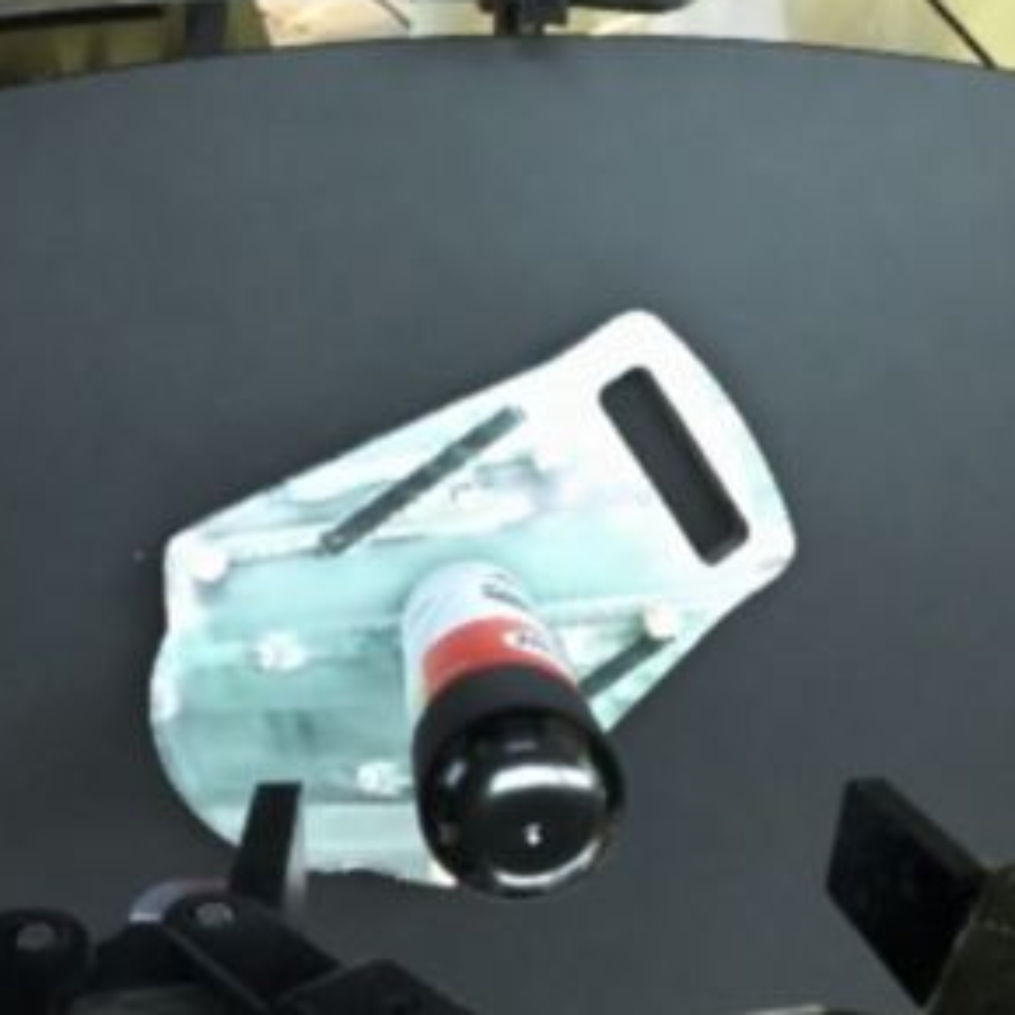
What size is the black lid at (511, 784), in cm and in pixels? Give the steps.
Actual span ≈ 5.0 cm
Edges: (420, 830), (608, 736)
Span in the image = √((608 − 420)² + (830 − 736)²) = 210 px
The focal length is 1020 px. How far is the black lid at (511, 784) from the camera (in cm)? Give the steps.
Distance = focal length × actual span / span in the image = 1020 × 5.0 / 210 = 24.3 cm
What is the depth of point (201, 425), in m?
0.41
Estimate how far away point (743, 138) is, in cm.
38.4
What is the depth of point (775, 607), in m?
0.43
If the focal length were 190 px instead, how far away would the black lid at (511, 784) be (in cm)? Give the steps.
Distance = focal length × actual span / span in the image = 190 × 5.0 / 210 = 4.5 cm
